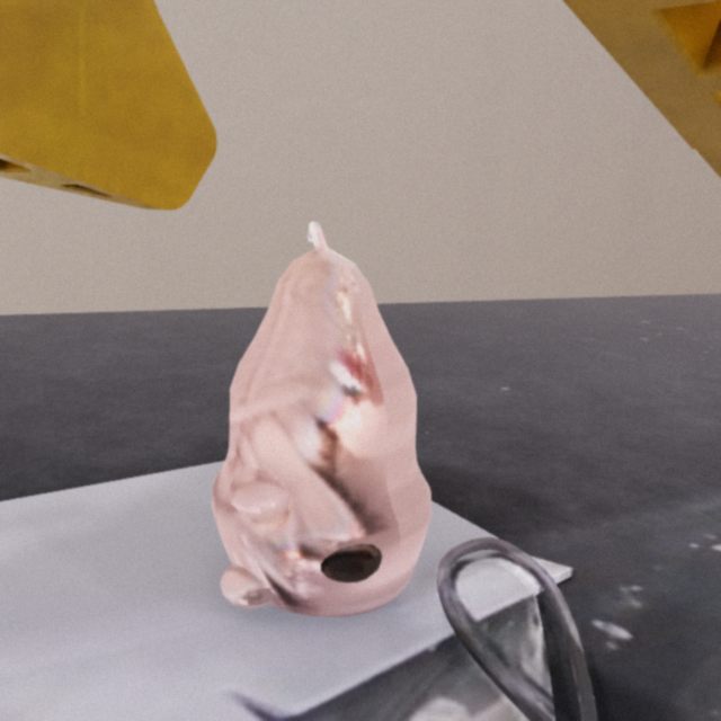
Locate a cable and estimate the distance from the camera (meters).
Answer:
(489, 542), 0.233 meters

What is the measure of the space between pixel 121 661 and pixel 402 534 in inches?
2.67

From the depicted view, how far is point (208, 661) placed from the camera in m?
0.191

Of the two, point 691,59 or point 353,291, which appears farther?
point 353,291

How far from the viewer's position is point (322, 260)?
0.205m

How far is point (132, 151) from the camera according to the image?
0.127 m

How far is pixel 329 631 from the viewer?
206 millimetres

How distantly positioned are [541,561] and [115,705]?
0.121 metres

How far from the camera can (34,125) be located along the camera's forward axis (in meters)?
0.116

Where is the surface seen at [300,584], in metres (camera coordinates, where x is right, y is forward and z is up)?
(-0.014, 0.203, -0.051)

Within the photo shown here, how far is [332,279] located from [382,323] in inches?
0.71

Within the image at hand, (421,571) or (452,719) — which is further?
(421,571)

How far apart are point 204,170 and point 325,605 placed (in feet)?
0.368

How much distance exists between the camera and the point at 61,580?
0.716 ft

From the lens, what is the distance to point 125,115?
12.6 cm

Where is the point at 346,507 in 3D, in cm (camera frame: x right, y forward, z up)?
(-0.3, 19.9, -3.3)

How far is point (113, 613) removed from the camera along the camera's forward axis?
0.206 metres

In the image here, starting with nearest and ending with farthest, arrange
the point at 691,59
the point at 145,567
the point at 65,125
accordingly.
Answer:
1. the point at 691,59
2. the point at 65,125
3. the point at 145,567

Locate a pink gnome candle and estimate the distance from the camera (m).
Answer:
(344, 421), 0.195 m
